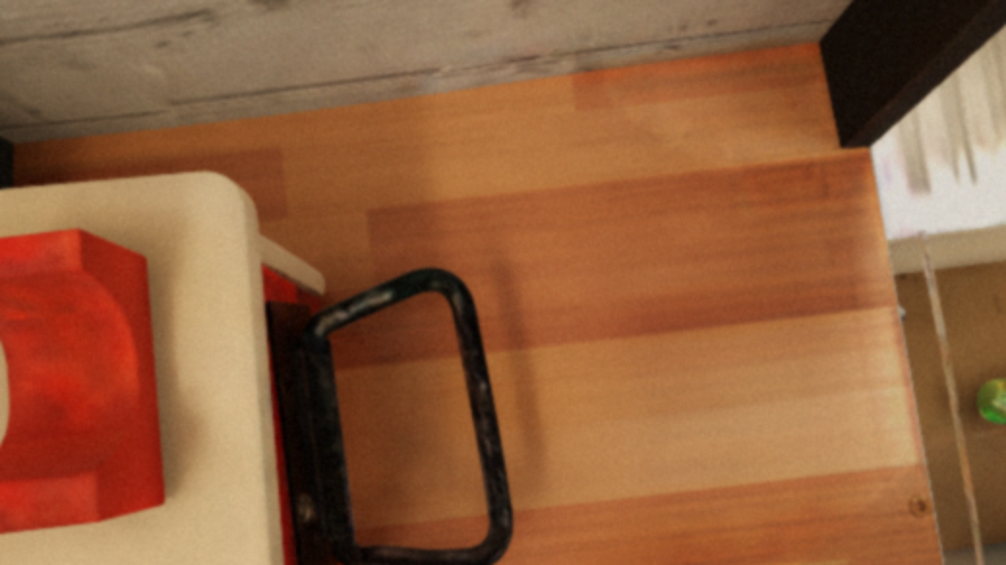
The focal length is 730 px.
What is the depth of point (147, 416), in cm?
16.9
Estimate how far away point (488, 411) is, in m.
0.239
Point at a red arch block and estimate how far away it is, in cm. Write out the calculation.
Position in the image: (64, 312)
Edges: (36, 234), (59, 526)
Size in pixels = √((59 − 36)² + (526 − 234)²) = 293 px
True size ≈ 6.0 cm
Distance = focal length × true size ÷ size in pixels = 730 × 6.0 ÷ 293 = 14.9 cm
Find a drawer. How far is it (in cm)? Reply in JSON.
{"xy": [314, 505], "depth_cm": 22.6}
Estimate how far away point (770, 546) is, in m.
0.275
